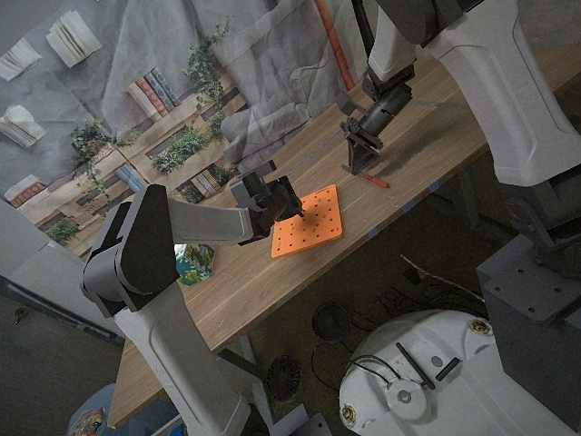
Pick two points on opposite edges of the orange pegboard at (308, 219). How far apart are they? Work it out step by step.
Physical size ≈ 20.6 cm
Opposite edges: (274, 231), (340, 209)
Size in pixels = sqrt((340 - 274)^2 + (231 - 209)^2) = 70 px
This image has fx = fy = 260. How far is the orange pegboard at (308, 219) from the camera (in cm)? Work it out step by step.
Depth = focal length * physical size / size in pixels = 260 * 20.6 / 70 = 76.5 cm
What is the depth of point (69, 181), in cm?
103.5
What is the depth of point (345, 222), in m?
0.643
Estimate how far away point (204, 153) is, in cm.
110.7
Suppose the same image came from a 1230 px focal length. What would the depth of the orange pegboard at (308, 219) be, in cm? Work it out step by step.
Depth = focal length * physical size / size in pixels = 1230 * 20.6 / 70 = 362.0 cm
